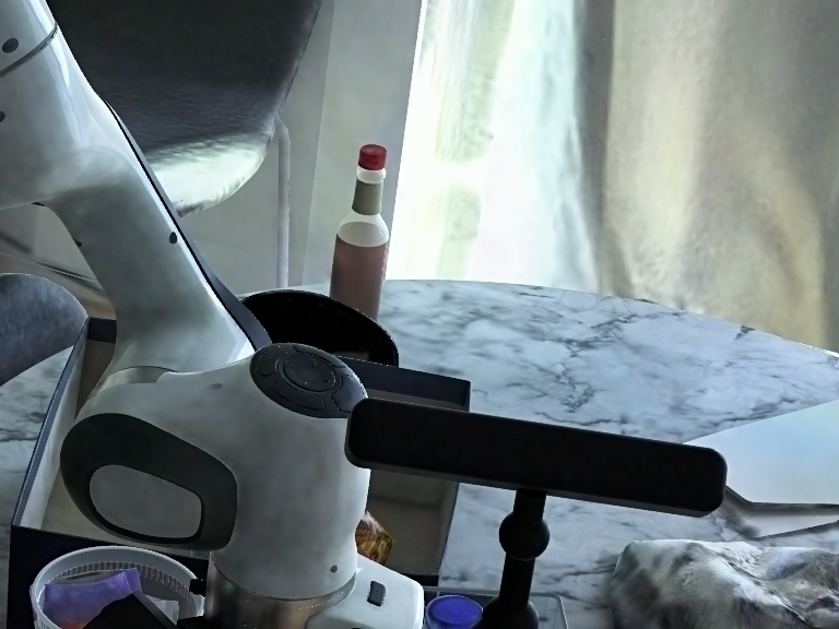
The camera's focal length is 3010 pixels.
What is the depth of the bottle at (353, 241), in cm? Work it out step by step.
Actual span ≈ 4.5 cm
Endpoints: (335, 239), (387, 246)
Span in pixels = sqrt((387 - 335)^2 + (246 - 239)^2) = 52 px
Distance = focal length * actual span / span in pixels = 3010 * 4.5 / 52 = 260.5 cm
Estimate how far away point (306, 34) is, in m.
3.656
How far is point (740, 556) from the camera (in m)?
2.333
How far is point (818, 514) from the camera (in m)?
2.433
